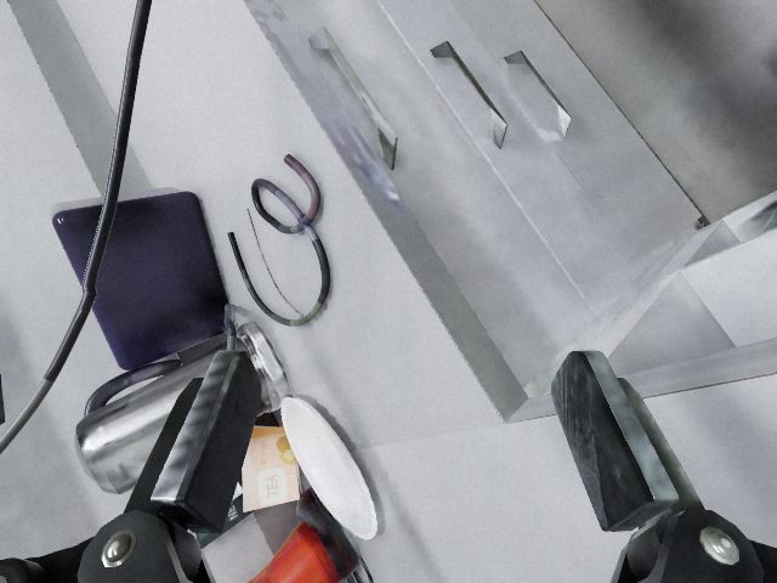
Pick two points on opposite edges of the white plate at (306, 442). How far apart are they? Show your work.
Actual size ~ 23.3 cm
Edge pixels: (286, 396), (372, 539)
Size in pixels = sqrt((372 - 286)**2 + (539 - 396)**2) = 167 px
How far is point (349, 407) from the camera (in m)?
0.449
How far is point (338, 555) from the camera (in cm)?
58.5
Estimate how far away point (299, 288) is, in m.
0.440
